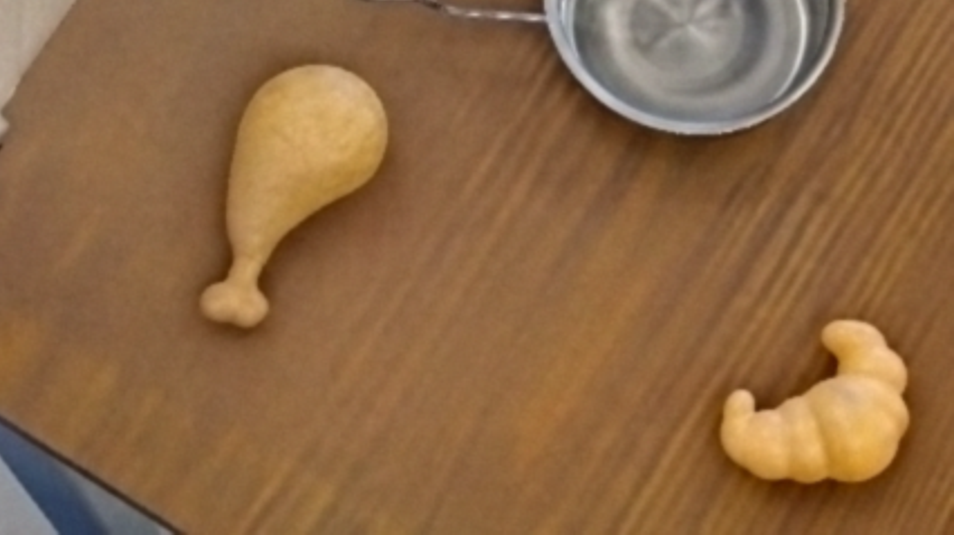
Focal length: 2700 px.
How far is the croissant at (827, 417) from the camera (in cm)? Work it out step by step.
Physical span ≈ 6.0 cm
Edges: (751, 472), (902, 364)
Span in pixels = √((902 - 751)² + (472 - 364)²) = 186 px
Distance = focal length · physical span / span in pixels = 2700 · 6.0 / 186 = 87.1 cm
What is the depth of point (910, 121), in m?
0.91
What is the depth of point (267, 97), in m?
0.90
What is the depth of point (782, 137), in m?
0.92
